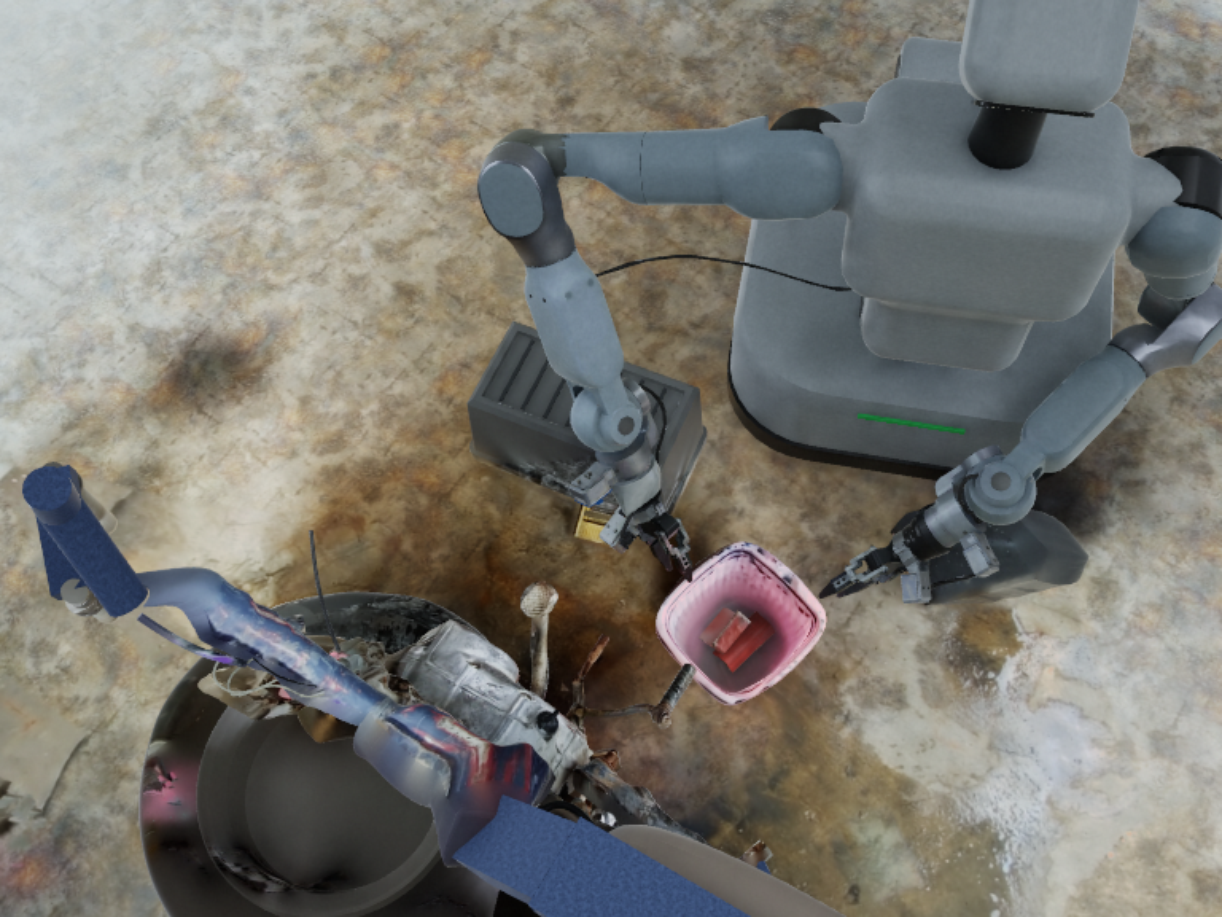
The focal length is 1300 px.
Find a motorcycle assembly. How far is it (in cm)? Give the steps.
Location: (419, 750)
Edge pixels: (398, 789), (525, 688)
Span in pixels = √((525 - 398)² + (789 - 688)²) = 162 px
True span ≈ 20.5 cm
Distance from the camera = focal length × true span / span in pixels = 1300 × 20.5 / 162 = 164.5 cm
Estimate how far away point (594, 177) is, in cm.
158.1
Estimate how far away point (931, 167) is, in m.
1.439
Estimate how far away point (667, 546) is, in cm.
186.2
